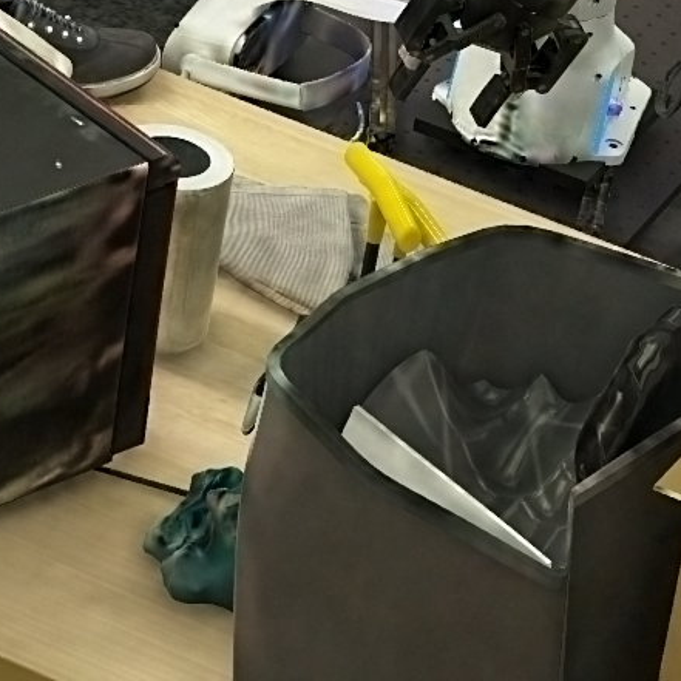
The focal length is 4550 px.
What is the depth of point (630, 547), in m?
3.025
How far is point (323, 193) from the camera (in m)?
3.755
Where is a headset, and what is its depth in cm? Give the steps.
Pixel: (243, 13)
Edges: (196, 4), (368, 66)
Size in pixels = sqrt((368 - 196)^2 + (66 - 4)^2) = 183 px
Physical size: about 16.7 cm
Distance from the camera = focal length * physical size / size in pixels = 4550 * 16.7 / 183 = 415.2 cm
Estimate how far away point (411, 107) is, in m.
4.186
